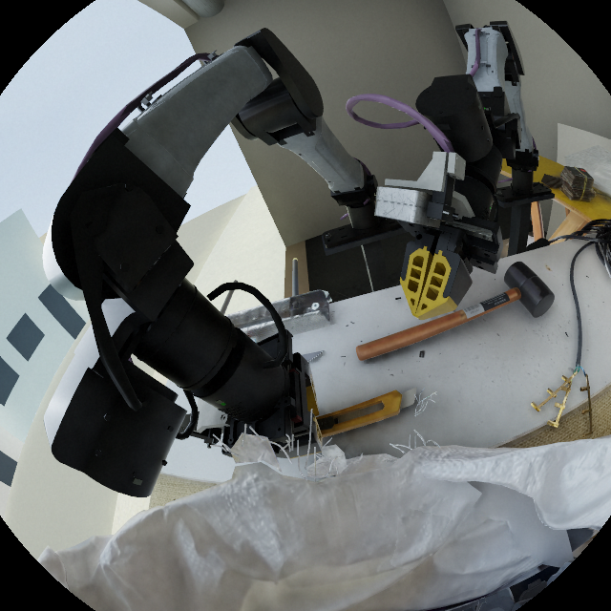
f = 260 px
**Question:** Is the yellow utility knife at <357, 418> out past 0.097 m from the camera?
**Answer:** yes

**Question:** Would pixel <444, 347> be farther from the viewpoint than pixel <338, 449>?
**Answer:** yes

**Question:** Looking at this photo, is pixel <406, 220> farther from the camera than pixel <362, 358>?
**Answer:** no

